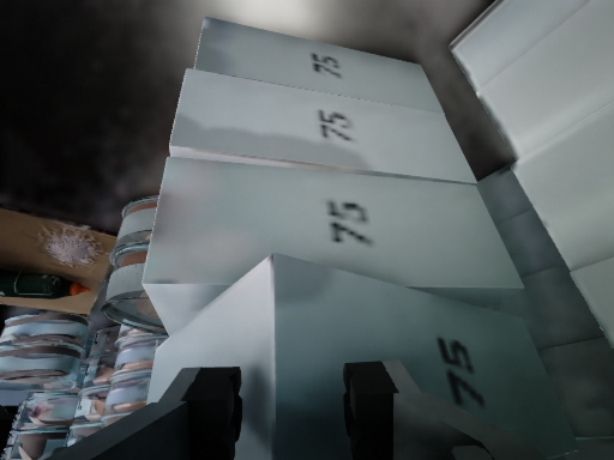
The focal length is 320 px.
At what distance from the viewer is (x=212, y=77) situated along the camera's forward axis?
0.18 meters

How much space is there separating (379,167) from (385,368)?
11.9 centimetres

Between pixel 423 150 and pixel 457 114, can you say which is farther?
pixel 457 114

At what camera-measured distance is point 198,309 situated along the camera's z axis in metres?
0.14

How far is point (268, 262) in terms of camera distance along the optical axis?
10.0 cm

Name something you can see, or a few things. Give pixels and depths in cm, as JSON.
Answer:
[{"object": "box", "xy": [277, 112], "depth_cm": 17.9}]

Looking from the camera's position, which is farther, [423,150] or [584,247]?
[423,150]

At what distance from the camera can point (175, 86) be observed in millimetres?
261

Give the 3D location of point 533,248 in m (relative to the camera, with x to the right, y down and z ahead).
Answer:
(0.227, 0.019, 0.319)

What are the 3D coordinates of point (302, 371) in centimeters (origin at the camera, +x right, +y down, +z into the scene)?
(-0.1, 3.8, 8.5)

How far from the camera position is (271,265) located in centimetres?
9.8

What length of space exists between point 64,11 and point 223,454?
0.924 feet

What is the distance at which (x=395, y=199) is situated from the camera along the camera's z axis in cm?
16.5

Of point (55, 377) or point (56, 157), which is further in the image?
point (55, 377)

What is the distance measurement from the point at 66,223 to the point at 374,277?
41.4cm

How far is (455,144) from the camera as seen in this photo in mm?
204

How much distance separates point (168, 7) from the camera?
21.5 cm

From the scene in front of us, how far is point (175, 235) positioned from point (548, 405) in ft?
0.63
